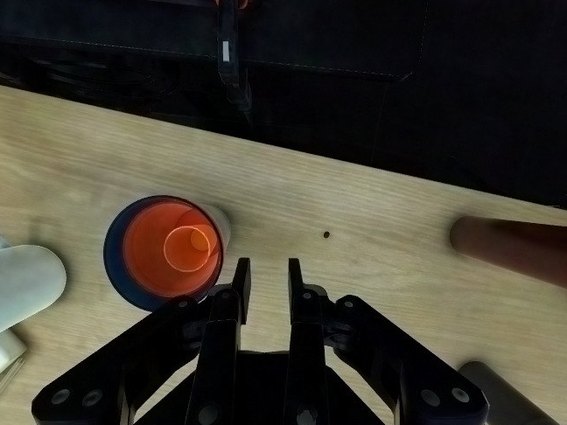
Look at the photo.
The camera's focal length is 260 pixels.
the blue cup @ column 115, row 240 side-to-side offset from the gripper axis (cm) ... left by 11.5
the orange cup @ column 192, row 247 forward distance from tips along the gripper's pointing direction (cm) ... 10.4
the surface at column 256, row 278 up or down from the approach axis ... down
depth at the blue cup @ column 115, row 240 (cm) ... 19.3
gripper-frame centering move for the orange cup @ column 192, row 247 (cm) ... left by 8.6, down by 3.3
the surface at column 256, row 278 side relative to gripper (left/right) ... left
